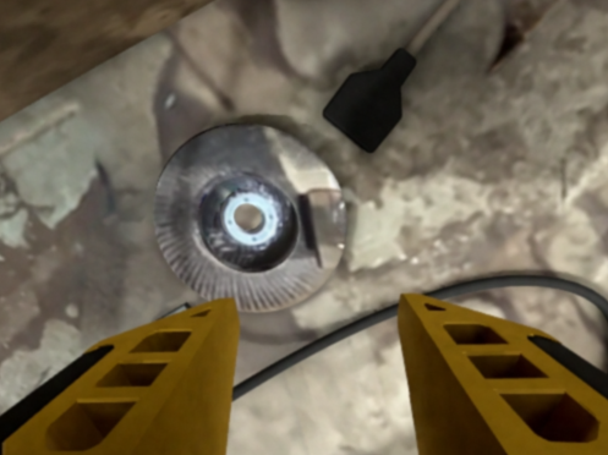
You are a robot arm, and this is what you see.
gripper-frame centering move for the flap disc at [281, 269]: Left 18 mm; down 39 mm.
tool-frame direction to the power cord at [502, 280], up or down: Down.
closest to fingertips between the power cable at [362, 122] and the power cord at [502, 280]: The power cable.
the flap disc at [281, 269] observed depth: 172 mm.
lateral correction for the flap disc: Left.
